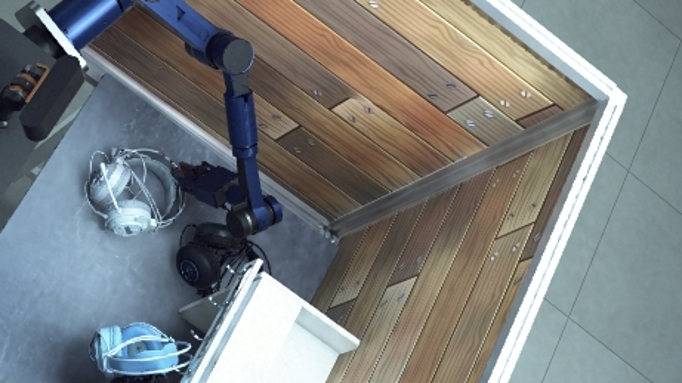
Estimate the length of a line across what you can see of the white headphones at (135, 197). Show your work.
Physical span ~ 19.5 cm
Endpoints: (135, 149), (135, 235)
Apparent span = 235 - 149 = 86 px
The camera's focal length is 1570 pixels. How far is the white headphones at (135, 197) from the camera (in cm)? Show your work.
Depth = focal length * physical span / apparent span = 1570 * 19.5 / 86 = 356.0 cm
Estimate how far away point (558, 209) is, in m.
2.707
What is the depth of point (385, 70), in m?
3.141
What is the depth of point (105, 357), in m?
3.087
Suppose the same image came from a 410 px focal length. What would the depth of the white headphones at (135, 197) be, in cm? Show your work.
Depth = focal length * physical span / apparent span = 410 * 19.5 / 86 = 93.0 cm
